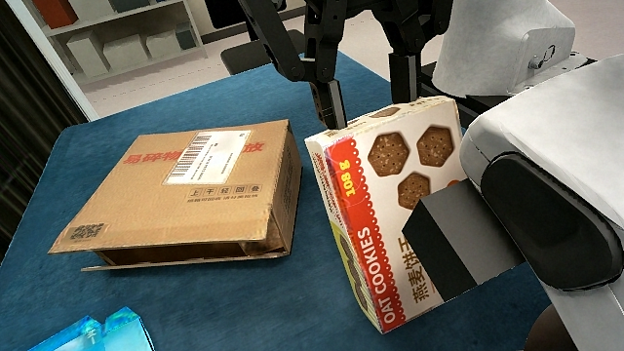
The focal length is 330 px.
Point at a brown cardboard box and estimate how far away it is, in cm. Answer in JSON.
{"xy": [235, 172], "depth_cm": 34.0}
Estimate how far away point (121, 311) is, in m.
0.321
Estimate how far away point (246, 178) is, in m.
0.329
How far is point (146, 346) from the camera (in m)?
0.289
